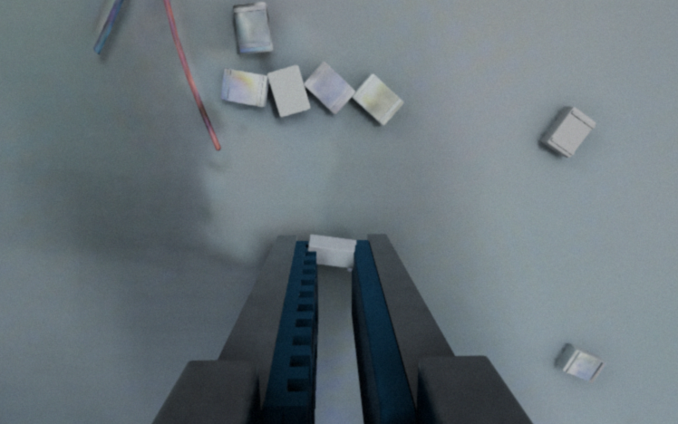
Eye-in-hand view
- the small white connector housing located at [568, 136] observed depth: 9.7 centimeters
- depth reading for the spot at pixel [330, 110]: 9.5 centimeters
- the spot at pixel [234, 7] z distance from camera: 9.0 centimeters
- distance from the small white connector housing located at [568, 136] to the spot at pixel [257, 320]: 7.7 centimeters
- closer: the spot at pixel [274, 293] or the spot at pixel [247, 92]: the spot at pixel [274, 293]
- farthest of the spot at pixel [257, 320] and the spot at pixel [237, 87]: the spot at pixel [237, 87]
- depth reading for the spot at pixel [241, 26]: 9.1 centimeters
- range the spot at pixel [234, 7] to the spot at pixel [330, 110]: 2.7 centimeters
